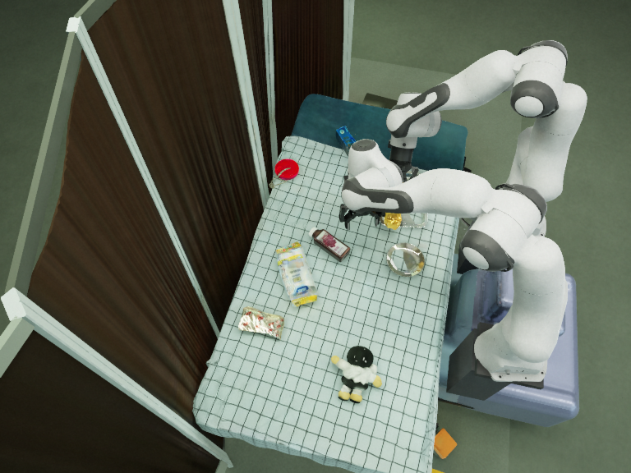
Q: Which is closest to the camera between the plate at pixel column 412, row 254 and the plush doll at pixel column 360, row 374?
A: plush doll
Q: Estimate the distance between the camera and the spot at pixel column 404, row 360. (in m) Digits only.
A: 1.58
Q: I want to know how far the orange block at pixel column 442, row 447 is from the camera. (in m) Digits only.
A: 2.09
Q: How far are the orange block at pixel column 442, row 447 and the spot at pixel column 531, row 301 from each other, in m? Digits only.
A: 1.20
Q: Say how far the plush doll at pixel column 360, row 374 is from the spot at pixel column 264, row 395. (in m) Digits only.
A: 0.30
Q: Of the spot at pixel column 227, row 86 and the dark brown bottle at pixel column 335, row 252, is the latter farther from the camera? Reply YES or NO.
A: YES
